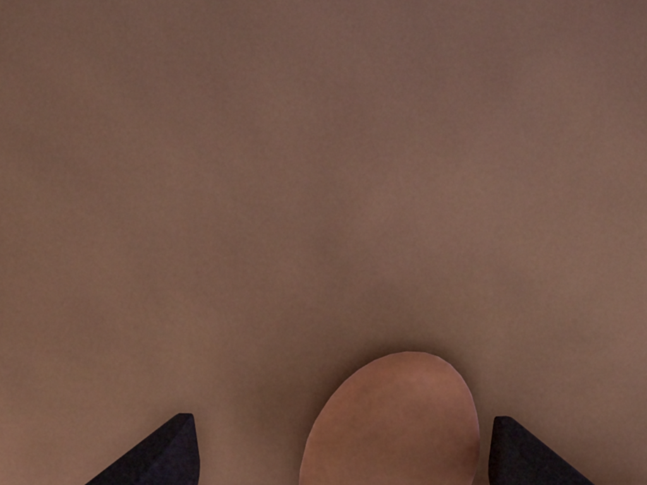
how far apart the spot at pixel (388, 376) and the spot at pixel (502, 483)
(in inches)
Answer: About 1.1 in, straight-line.
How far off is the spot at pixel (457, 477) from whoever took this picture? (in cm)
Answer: It's 10.3 cm away.
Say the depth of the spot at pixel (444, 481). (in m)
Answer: 0.103 m, roughly.
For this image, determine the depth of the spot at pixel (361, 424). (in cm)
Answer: Somewhere near 10.1 cm.
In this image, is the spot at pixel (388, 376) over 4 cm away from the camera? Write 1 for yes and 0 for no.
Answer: 1
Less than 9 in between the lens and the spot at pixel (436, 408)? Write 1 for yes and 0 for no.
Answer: 1
